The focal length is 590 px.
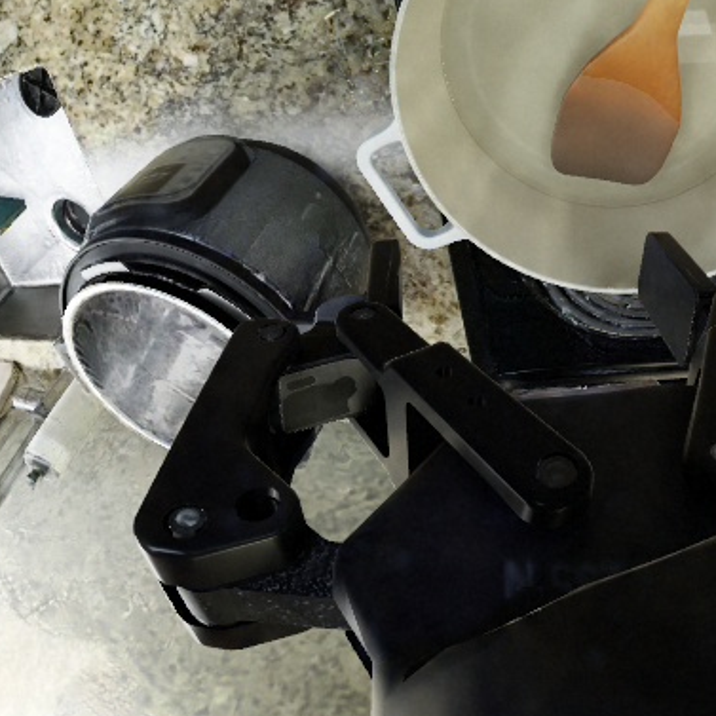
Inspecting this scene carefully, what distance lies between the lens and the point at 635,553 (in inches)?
2.70

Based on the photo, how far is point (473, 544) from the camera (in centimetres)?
7.4

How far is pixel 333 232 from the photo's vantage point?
1.533ft

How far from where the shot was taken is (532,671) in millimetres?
40

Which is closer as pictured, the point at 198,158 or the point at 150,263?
the point at 150,263

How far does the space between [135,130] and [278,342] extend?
52.5 cm

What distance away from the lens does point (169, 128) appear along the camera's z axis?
1.735 ft

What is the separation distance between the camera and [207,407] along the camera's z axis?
98mm

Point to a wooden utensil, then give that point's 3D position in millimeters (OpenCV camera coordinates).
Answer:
(629,61), at (158, -171, 290)

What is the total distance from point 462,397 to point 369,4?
417 millimetres

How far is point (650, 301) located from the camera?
150 millimetres

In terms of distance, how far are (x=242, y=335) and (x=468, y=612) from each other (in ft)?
0.229

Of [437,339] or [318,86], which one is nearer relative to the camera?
[318,86]

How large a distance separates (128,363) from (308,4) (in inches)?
13.83

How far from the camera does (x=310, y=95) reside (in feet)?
1.543

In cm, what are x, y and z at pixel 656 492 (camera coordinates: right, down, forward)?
(4.1, 2.1, 7.6)

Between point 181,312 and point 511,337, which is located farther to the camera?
point 181,312

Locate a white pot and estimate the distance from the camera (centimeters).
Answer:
[525,94], 33.7 centimeters

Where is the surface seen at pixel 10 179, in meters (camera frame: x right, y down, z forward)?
(-0.595, -0.271, 0.855)
